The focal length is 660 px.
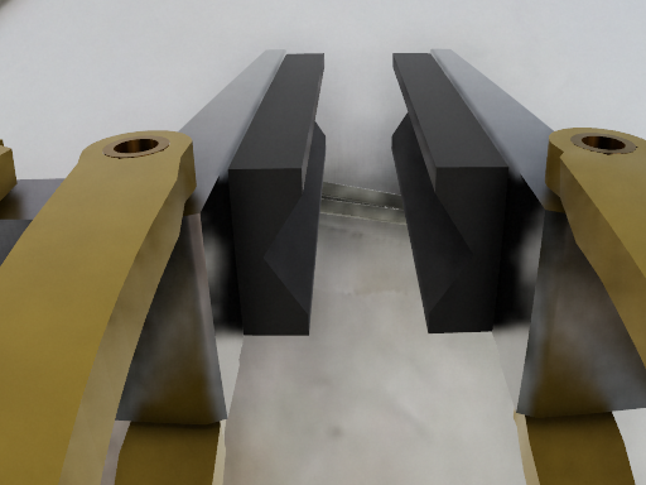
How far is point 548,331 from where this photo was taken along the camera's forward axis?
0.057 metres

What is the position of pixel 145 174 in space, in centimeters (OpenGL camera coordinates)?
(-1.4, 0.5, -4.9)

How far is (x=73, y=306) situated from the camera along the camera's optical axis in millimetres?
32

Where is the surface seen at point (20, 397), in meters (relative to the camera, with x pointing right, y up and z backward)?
(-0.013, -0.007, -0.025)

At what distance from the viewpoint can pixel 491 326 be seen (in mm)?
73

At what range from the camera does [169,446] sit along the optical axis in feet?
0.197

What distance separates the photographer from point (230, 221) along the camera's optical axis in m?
0.067

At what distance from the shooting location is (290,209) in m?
0.067

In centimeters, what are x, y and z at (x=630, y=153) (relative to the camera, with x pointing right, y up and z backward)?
(2.6, 0.7, -5.1)

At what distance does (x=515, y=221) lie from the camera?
6.2cm

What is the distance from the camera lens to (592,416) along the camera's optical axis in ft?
0.201

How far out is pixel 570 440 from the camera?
0.191ft
